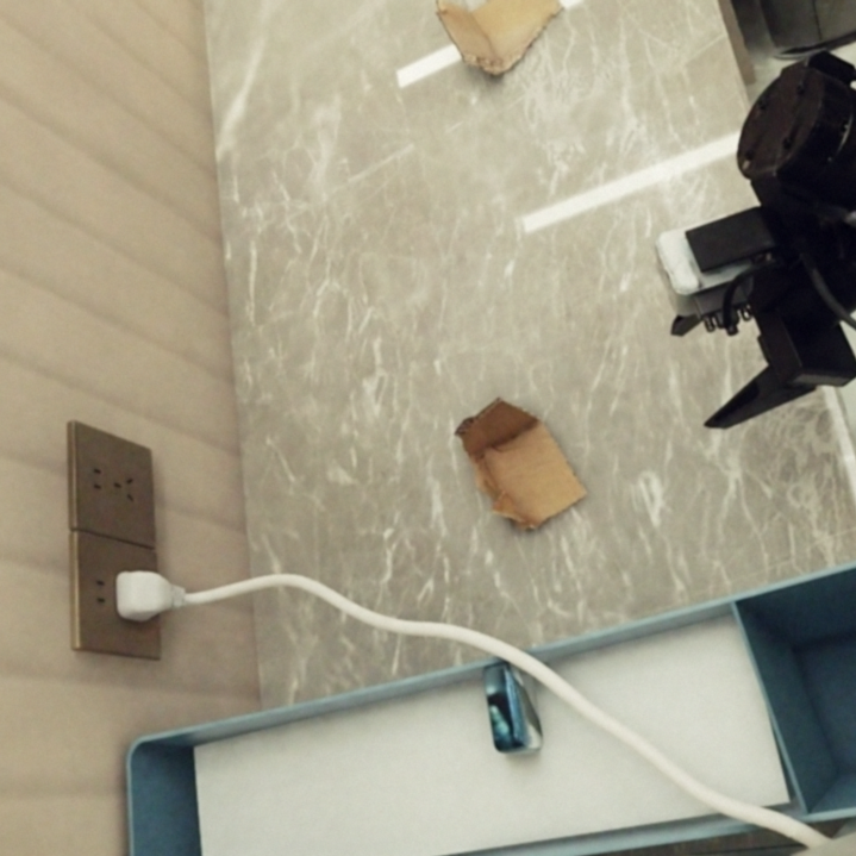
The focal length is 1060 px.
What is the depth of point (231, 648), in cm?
90.3
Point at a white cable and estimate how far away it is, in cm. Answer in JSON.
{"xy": [480, 642], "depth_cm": 62.5}
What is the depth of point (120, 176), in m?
0.96
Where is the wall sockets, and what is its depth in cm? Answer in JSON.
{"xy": [112, 516], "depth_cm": 79.8}
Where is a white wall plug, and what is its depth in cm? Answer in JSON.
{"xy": [145, 592], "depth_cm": 77.5}
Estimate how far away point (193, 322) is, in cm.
99.6
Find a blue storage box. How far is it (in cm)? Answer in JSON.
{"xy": [839, 678], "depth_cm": 68.5}
